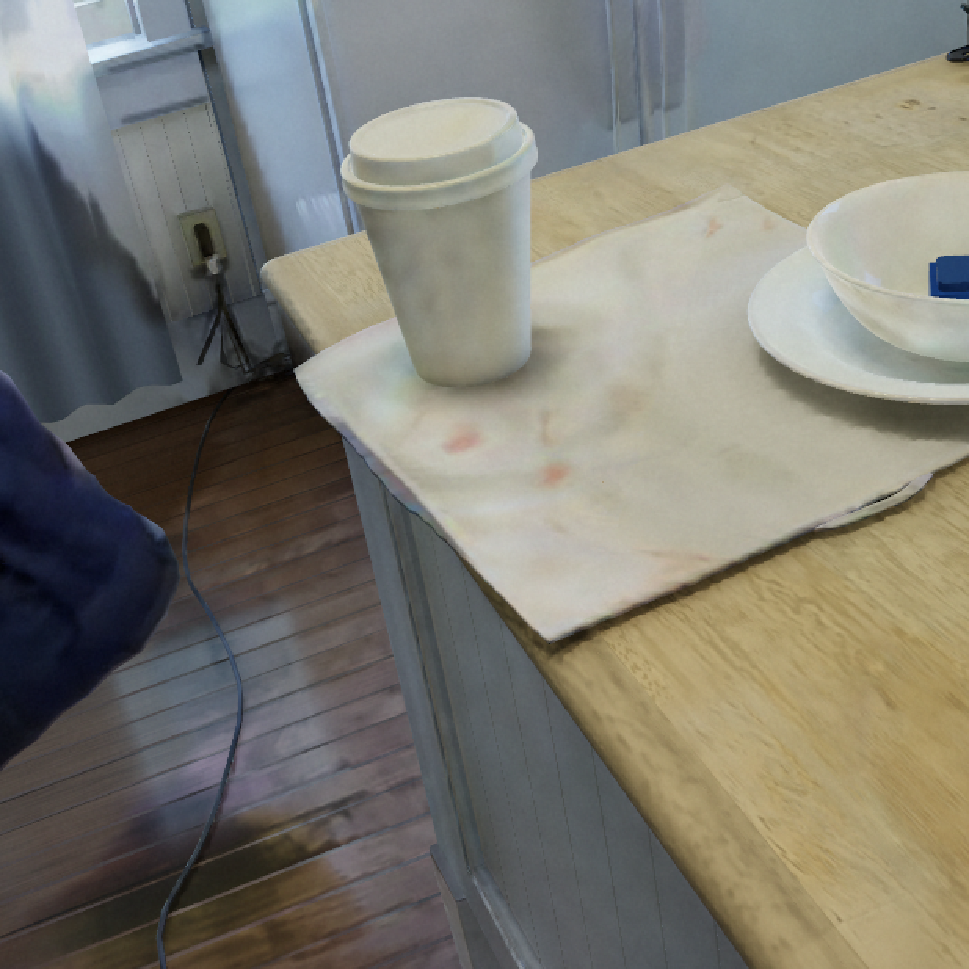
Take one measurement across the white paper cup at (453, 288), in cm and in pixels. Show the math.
Actual size ≈ 6.6 cm
Edge pixels: (390, 300), (529, 274)
Size in pixels = √((529 - 390)² + (300 - 274)²) = 141 px
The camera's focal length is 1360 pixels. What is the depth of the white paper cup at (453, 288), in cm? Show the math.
Depth = focal length × actual size / size in pixels = 1360 × 6.6 / 141 = 63.7 cm
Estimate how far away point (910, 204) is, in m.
0.646
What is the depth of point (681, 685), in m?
0.454
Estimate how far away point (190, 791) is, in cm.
172.0
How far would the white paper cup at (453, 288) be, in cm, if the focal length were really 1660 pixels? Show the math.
Depth = focal length × actual size / size in pixels = 1660 × 6.6 / 141 = 77.7 cm
